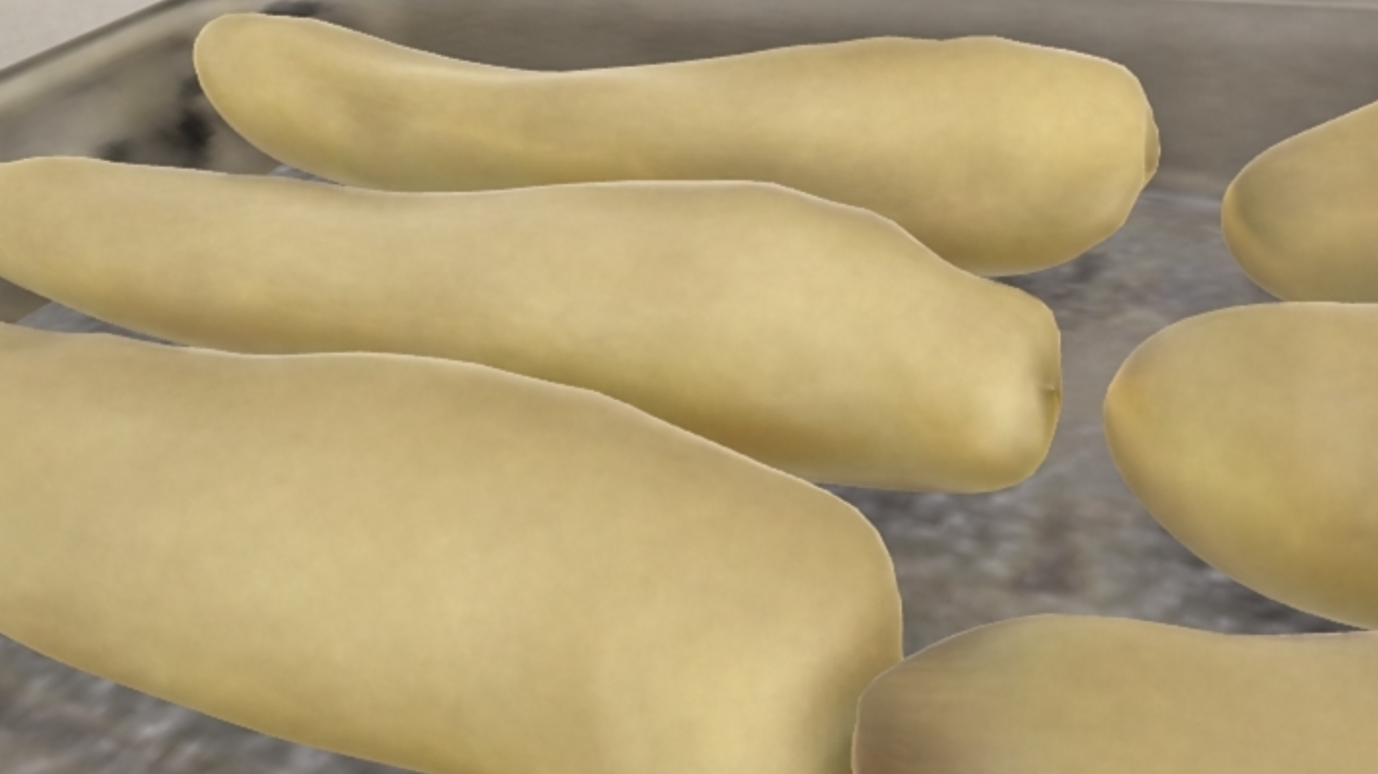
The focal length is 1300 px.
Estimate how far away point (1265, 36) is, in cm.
17.1
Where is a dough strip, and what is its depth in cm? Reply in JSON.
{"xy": [424, 532], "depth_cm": 8.8}
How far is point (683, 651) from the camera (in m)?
0.077
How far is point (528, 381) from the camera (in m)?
0.102
